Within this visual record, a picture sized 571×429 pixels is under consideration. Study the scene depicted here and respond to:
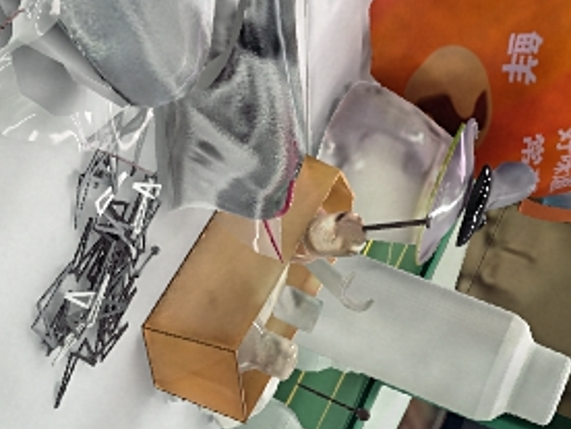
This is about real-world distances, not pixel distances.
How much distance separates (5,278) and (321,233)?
0.636 ft

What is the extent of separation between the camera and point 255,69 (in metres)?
0.392

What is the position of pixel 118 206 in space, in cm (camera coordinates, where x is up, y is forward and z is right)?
(0.3, 39.7, -6.1)

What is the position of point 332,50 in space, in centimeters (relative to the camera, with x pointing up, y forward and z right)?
(9.3, 62.6, 2.6)

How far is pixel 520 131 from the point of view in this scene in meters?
0.714

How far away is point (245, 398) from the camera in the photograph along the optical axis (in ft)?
1.688

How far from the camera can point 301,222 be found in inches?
19.92

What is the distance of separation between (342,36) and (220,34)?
0.249m

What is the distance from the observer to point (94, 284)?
1.268 feet

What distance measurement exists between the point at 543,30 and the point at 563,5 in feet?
0.064

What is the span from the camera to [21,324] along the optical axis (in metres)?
0.355

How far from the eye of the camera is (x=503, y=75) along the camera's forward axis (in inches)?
28.16

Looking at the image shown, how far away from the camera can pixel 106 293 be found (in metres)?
0.395

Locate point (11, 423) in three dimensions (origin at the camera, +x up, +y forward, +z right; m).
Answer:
(-0.074, 0.377, -0.097)

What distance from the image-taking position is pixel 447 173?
2.147ft
